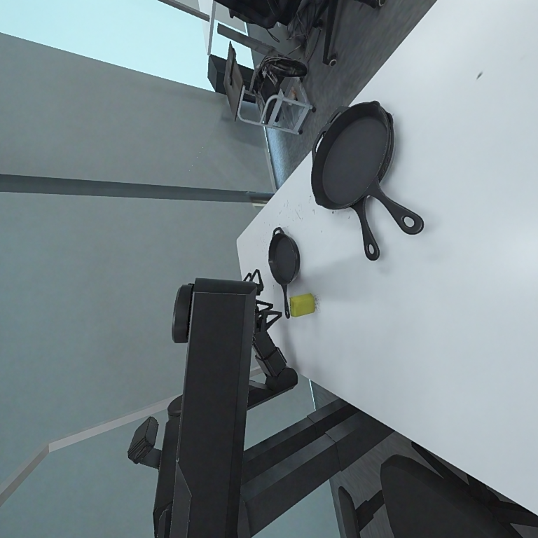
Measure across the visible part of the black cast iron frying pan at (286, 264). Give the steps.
Real span ≈ 33.0 cm
Edge pixels: (284, 233), (284, 311)
Span in the image = 311 - 233 = 78 px
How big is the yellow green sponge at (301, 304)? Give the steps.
Real span ≈ 8.9 cm
Edge pixels: (290, 307), (314, 302)
Span in the image = √((314 - 290)² + (307 - 302)²) = 25 px
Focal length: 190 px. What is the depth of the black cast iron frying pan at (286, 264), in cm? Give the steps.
Depth = focal length · real span / span in the image = 190 · 33.0 / 78 = 80.4 cm
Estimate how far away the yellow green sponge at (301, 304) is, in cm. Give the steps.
Depth = focal length · real span / span in the image = 190 · 8.9 / 25 = 67.6 cm
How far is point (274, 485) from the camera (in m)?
0.45
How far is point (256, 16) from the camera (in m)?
1.14
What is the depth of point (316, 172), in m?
0.55
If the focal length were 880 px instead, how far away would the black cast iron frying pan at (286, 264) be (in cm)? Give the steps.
Depth = focal length · real span / span in the image = 880 · 33.0 / 78 = 372.3 cm
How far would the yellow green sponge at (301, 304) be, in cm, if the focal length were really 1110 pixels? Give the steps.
Depth = focal length · real span / span in the image = 1110 · 8.9 / 25 = 395.2 cm
